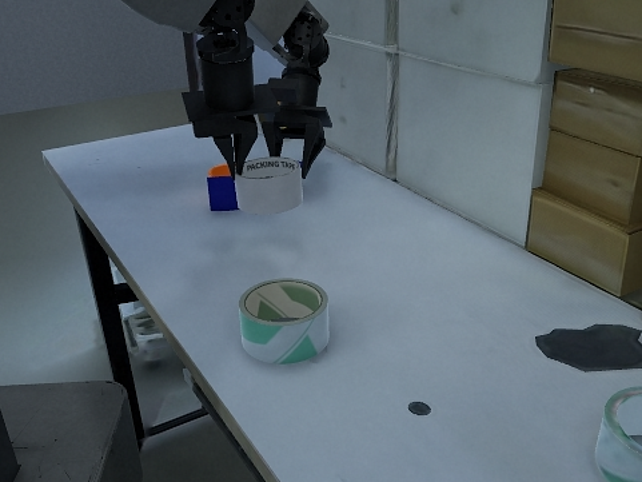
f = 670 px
(1) how far away is the brown box near 578,239 from the camera in this shot
[centimeters]
Solution: 79
(2) Is the spot at pixel 583,341 set back farther from the camera than the spot at pixel 475,128?
Solution: No.
(3) At what distance from the camera does the spot at pixel 455,481 appear in centimeters?
Solution: 52
